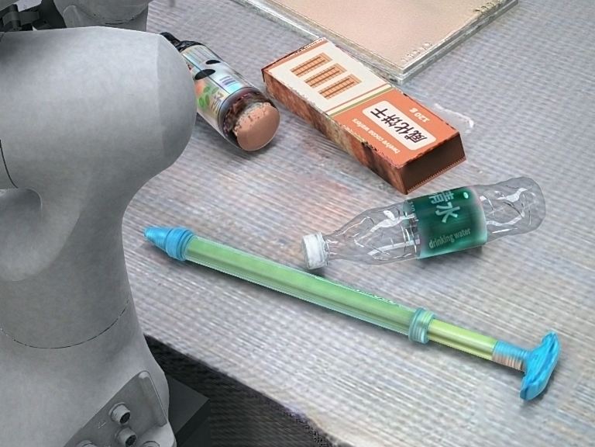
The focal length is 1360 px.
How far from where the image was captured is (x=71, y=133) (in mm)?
912

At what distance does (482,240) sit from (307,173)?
21.3 cm

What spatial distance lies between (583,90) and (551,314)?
33.3 centimetres

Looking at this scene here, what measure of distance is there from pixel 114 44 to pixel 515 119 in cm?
64.1

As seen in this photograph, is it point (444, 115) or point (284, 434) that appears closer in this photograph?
point (284, 434)

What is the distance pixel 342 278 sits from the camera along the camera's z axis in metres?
1.304

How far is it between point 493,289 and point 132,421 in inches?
14.56

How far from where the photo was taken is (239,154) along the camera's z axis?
144.0cm

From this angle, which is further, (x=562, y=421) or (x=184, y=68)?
(x=562, y=421)

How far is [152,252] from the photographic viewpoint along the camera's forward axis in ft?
4.405

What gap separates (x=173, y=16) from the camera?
1626mm

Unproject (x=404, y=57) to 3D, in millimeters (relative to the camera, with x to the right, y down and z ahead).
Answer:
(119, -184, 1517)

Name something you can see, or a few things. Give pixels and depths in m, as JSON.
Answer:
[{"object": "orange biscuit box", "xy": [371, 130], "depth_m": 1.405}, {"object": "notebook", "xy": [259, 6], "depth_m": 1.616}, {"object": "clear plastic bottle", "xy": [522, 198], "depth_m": 1.292}]

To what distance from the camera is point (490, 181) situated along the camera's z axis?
1390 mm

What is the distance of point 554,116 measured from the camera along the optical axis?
1458 mm

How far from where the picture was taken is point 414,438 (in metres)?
1.165

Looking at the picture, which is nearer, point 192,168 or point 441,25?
point 192,168

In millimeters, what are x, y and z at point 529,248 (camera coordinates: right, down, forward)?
(224, 24, 1318)
